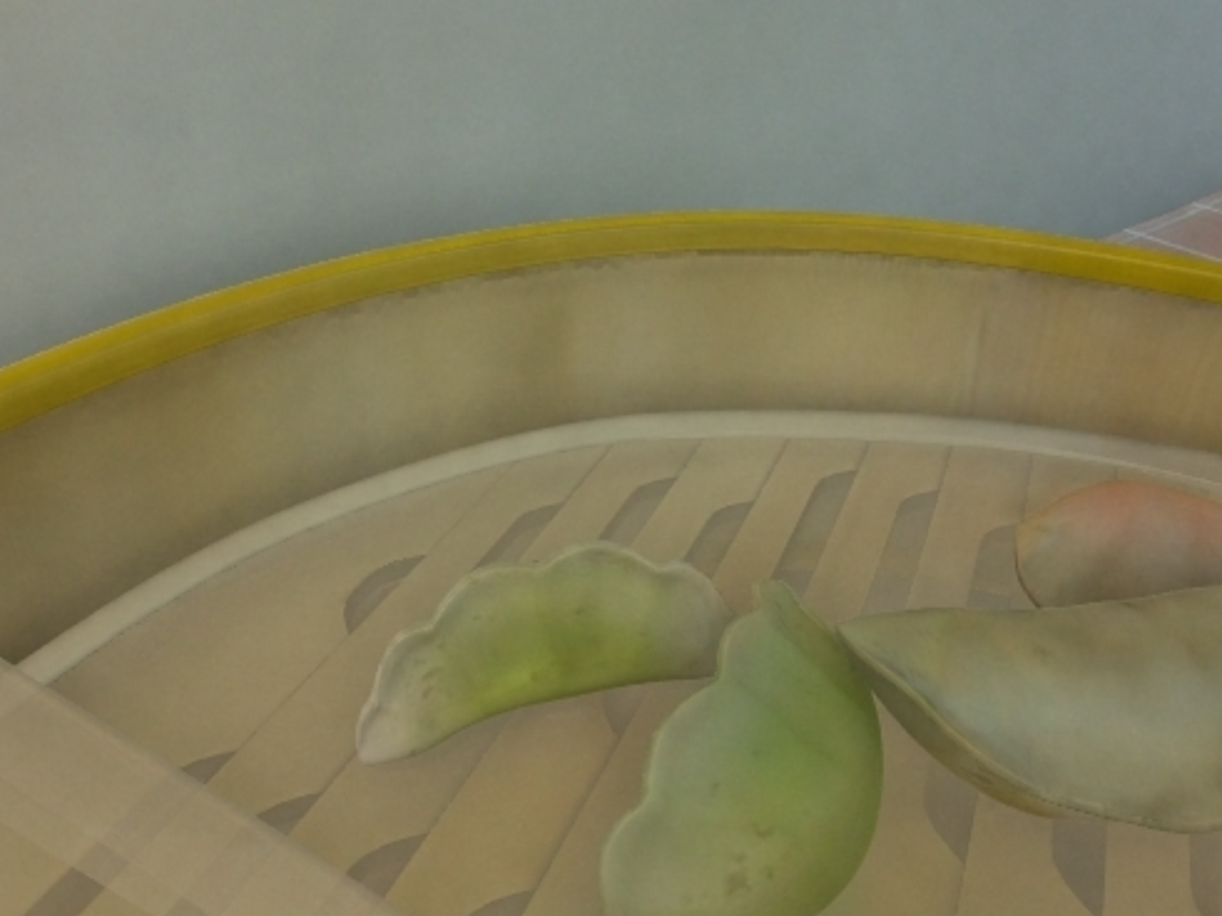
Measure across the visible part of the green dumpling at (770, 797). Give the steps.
Actual span ≈ 2.5 cm
Opposite edges: (652, 740), (870, 845)
Apparent span = √((870 − 652)² + (845 − 740)²) = 242 px
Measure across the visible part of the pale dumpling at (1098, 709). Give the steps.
Actual span ≈ 2.4 cm
Opposite edges: (1090, 602), (1107, 823)
Apparent span = √((1107 − 1090)² + (823 − 602)²) = 222 px
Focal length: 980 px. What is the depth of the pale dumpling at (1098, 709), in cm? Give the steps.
Distance from the camera = focal length × actual span / apparent span = 980 × 2.4 / 222 = 10.6 cm
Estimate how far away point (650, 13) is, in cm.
18.3
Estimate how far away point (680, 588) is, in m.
0.117
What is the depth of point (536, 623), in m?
0.112
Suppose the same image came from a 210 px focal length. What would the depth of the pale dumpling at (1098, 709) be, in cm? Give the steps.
Distance from the camera = focal length × actual span / apparent span = 210 × 2.4 / 222 = 2.3 cm
